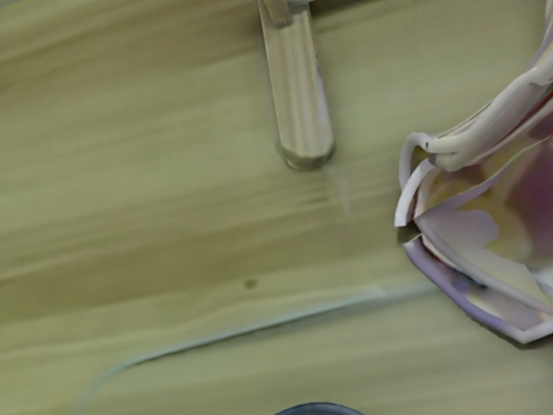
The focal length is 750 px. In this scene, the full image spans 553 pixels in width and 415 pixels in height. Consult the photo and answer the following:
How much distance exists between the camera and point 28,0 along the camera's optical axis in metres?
0.57

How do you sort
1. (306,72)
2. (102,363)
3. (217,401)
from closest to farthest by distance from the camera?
(217,401)
(102,363)
(306,72)

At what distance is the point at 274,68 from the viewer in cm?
45.6

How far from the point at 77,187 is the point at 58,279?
0.06m

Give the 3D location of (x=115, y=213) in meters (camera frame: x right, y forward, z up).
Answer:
(-0.100, 0.458, -0.004)

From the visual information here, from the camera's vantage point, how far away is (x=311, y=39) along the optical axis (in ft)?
1.50

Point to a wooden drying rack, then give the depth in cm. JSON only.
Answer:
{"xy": [303, 106], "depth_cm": 43.8}

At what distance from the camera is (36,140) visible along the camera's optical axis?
19.89 inches

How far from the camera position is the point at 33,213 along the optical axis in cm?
47.7

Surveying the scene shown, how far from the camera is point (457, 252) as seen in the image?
0.38m

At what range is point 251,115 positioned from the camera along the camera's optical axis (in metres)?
0.46

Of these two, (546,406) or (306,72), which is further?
(306,72)

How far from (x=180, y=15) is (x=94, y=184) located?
0.441 feet

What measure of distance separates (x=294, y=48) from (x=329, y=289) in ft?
0.50

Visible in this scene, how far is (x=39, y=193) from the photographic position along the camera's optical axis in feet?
1.59

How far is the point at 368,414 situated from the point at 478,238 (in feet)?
0.34

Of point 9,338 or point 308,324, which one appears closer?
point 308,324

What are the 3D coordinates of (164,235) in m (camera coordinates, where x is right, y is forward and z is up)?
(-0.066, 0.441, -0.016)
